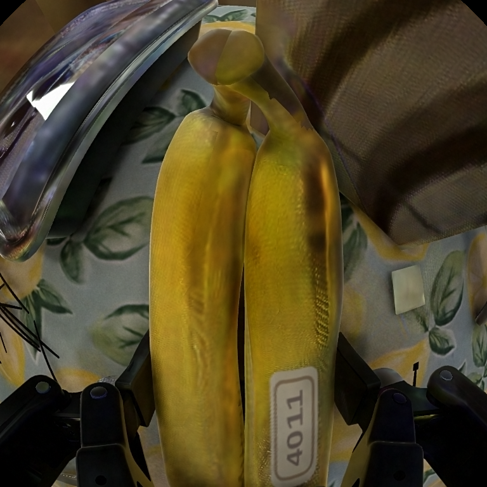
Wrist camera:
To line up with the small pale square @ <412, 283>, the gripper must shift right.
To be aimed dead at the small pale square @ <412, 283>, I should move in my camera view up.
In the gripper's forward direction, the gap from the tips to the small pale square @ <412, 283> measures 0.006 metres.
